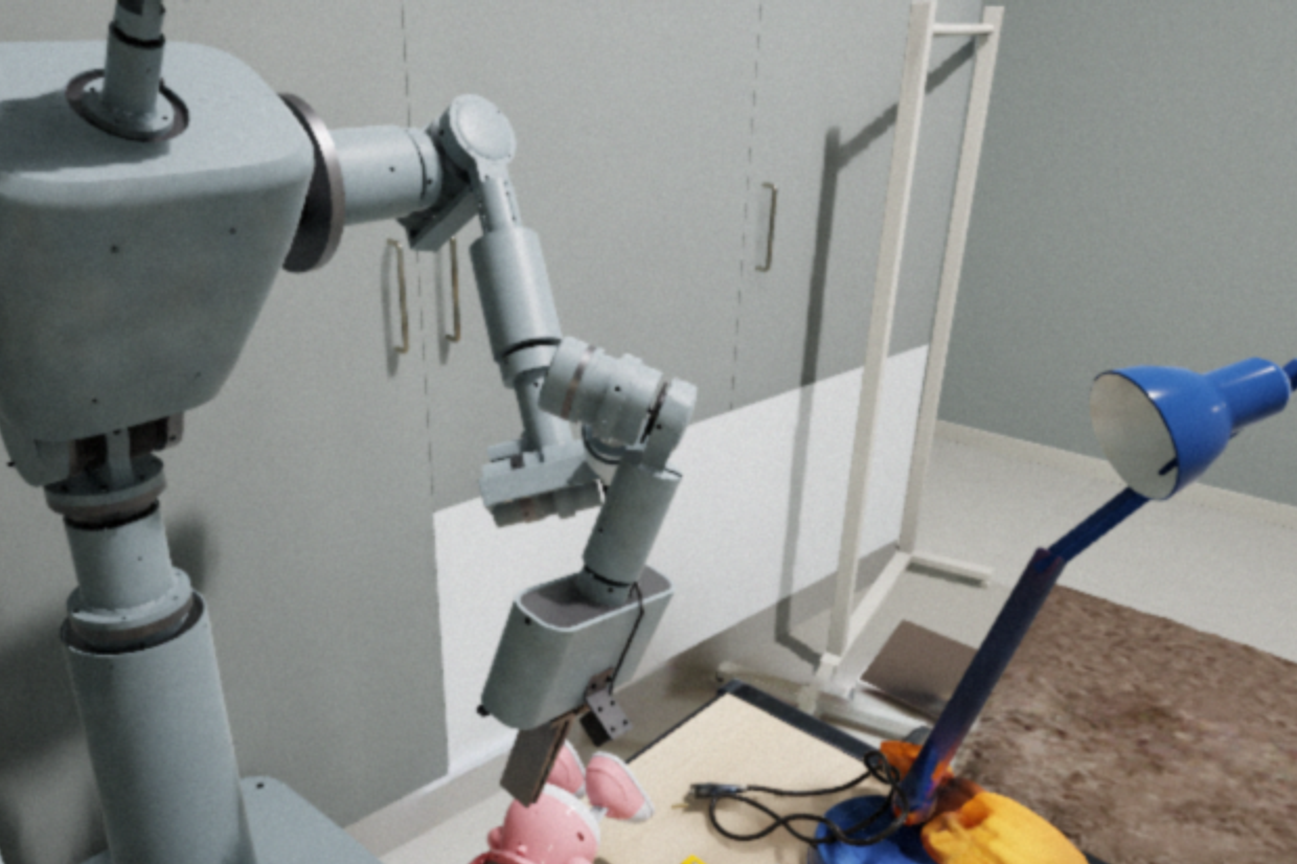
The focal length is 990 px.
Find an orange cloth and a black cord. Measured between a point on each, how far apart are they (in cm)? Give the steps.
Orange cloth: pixel (971, 831), depth ≈ 86.8 cm
Black cord: pixel (714, 787), depth ≈ 97.7 cm
Gap in the image plane ≈ 20.4 cm
Depth gap = 97.7 - 86.8 = 10.9 cm
Distance = √(gap in the image plane² + depth gap²) = √(20.4² + 10.9²) = 23.1 cm
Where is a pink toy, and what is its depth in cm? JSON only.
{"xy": [565, 839], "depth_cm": 82.6}
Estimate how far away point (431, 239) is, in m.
1.127
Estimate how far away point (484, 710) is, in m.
0.664
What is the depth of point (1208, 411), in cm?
73.3
